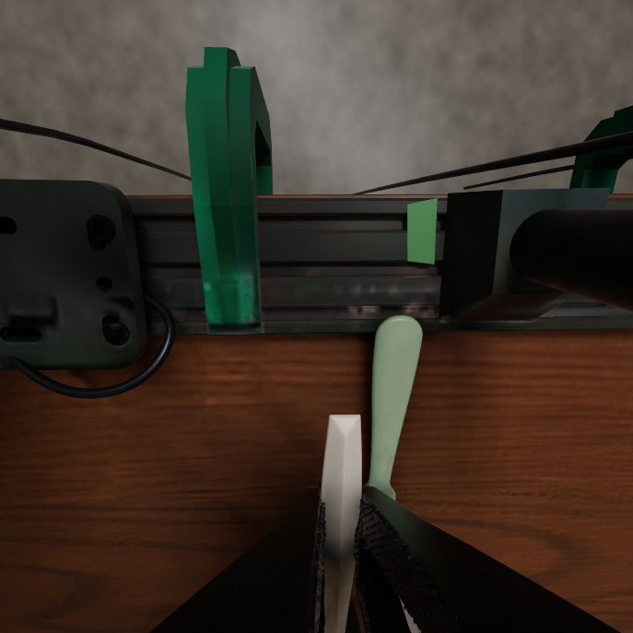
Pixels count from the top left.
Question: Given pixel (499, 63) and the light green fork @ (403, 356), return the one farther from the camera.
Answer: Pixel (499, 63), I'd say.

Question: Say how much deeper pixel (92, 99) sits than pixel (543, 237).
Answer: 70.9 centimeters, approximately.

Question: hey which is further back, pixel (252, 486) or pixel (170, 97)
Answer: Pixel (170, 97), I'd say.

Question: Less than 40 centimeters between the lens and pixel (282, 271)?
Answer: Yes.

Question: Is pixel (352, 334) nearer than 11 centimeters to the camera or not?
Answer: No.

